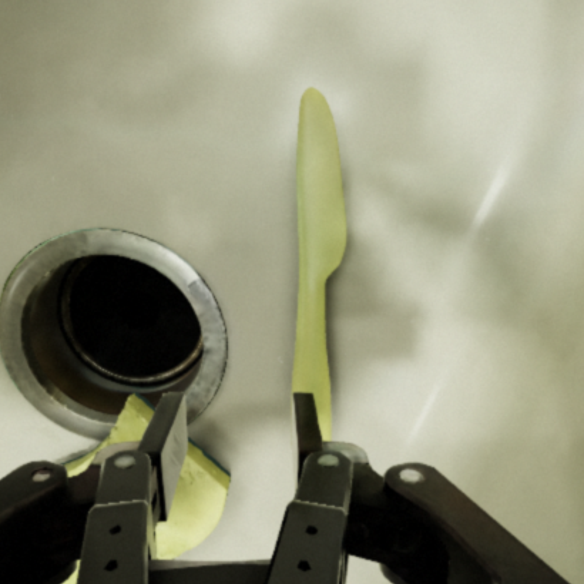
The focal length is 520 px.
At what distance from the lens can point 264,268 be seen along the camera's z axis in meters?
0.24

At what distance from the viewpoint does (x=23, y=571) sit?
0.12 metres

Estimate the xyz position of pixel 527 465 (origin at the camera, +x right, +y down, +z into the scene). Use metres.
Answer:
(0.093, 0.069, 0.210)

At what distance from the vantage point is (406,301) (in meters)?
0.24

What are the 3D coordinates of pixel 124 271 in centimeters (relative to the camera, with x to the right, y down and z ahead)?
(-9.5, -1.2, 29.3)

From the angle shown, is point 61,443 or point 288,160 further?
point 61,443

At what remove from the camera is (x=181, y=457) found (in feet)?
0.53

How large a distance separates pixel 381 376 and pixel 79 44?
19.7cm

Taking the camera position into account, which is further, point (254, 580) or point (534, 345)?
point (534, 345)

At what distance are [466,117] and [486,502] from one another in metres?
0.16

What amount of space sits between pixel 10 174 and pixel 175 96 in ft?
0.27

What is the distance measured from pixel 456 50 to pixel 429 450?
0.576ft

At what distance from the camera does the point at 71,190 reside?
231mm

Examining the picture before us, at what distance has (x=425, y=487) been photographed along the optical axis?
117 millimetres

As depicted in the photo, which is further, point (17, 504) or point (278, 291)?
point (278, 291)

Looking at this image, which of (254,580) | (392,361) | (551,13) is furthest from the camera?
(392,361)

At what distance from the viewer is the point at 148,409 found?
0.26 meters

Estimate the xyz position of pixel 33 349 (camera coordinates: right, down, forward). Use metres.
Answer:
(-0.133, 0.030, 0.263)

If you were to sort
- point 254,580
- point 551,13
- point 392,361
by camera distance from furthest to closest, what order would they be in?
point 392,361 → point 551,13 → point 254,580

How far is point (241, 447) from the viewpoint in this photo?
269 millimetres

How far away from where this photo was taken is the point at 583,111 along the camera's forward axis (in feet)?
0.69

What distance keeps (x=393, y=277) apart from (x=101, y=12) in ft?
0.54

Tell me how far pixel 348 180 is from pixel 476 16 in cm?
7.7
